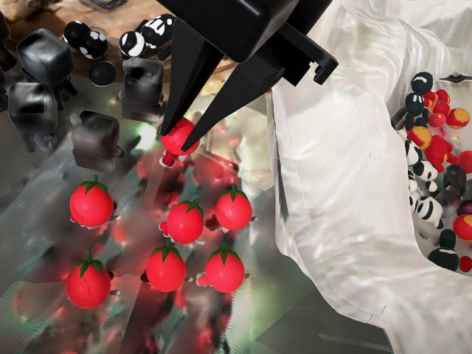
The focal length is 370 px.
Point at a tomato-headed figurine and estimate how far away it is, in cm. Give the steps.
Position in the image: (82, 293)
Opposite edges: (75, 263), (103, 302)
Size in pixels = √((103 - 75)² + (302 - 263)²) = 48 px
True size ≈ 2.8 cm
Depth = focal length × true size / size in pixels = 370 × 2.8 / 48 = 21.6 cm
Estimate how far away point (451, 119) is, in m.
0.380
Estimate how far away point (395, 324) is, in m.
0.224
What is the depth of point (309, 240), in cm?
28.3
